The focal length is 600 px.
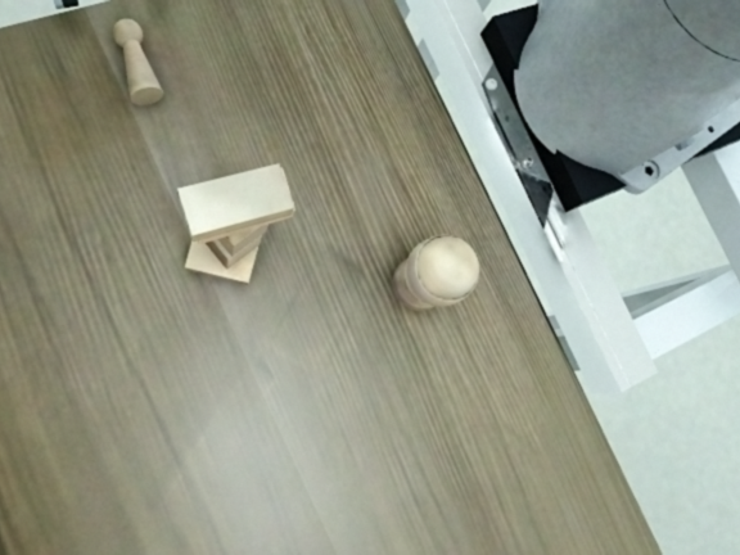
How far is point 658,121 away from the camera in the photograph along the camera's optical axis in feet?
1.404

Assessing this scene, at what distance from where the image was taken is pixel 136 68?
1.363 ft

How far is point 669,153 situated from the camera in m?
0.508

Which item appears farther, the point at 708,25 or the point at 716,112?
the point at 716,112

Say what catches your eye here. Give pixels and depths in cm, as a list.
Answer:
- wooden egg cup (419, 297): 41.2 cm
- wooden cube (229, 242): 36.4 cm
- flat square wooden block (195, 255): 41.3 cm

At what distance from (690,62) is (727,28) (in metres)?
0.031

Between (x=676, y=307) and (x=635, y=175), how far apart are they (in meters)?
0.152

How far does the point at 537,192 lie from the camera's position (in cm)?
50.7

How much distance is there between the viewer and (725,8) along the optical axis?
33.8cm

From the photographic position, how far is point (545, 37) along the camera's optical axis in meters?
0.471

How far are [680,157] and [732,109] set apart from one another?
7.9 cm

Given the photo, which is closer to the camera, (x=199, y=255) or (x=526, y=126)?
(x=199, y=255)

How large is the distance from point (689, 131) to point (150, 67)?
0.385 m

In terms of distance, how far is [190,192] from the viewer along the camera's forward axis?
0.332 m

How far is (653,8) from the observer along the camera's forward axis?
369 millimetres

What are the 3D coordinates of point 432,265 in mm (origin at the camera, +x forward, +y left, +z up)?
(389, -40, 8)

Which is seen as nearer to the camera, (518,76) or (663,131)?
(663,131)

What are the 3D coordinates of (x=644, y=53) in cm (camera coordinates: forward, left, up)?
(38.9, -17.5, 14.3)
